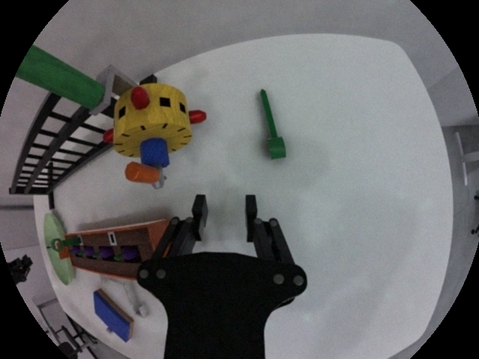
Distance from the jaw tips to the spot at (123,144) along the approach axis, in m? 0.01 m.
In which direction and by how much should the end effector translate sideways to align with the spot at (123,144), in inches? 3 in to the left.
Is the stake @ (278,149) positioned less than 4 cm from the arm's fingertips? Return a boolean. False
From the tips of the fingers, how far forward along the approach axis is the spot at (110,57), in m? 0.12 m.
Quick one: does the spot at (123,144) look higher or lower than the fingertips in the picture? Higher.
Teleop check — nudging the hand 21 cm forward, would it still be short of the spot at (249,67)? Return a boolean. False
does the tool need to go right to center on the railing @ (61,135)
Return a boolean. False
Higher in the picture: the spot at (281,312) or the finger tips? The finger tips.
